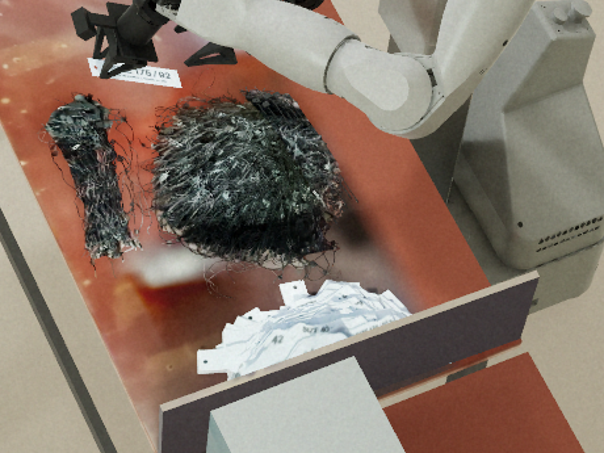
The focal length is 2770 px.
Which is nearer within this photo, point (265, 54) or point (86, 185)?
point (265, 54)

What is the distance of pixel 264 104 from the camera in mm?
4512

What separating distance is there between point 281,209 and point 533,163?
70.7cm

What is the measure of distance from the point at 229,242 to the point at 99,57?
35.7cm

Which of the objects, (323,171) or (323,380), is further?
(323,171)

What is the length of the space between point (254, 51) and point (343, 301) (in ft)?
1.51

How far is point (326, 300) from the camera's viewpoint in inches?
170.48

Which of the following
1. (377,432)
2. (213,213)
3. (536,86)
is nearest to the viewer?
(377,432)

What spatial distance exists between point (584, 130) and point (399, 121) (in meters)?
1.09

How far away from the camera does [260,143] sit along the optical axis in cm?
444.9

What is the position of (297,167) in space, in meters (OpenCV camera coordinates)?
(-0.007, -0.095, 4.441)

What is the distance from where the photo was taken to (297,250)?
4.40 meters

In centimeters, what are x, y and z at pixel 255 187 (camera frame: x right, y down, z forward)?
(-7.4, -6.3, 441.3)

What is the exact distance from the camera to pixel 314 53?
157.90 inches

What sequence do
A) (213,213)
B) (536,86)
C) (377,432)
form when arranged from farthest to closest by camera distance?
(536,86)
(213,213)
(377,432)

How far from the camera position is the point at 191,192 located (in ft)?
14.48

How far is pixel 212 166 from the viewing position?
14.506 feet

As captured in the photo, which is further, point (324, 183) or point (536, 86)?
point (536, 86)

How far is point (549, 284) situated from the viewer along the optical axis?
5.12 m

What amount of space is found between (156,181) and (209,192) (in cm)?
9.4

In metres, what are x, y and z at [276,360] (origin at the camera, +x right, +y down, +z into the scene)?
(-0.039, 0.206, 4.254)

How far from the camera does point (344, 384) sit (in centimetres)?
401.4

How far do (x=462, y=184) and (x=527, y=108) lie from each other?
0.22 metres
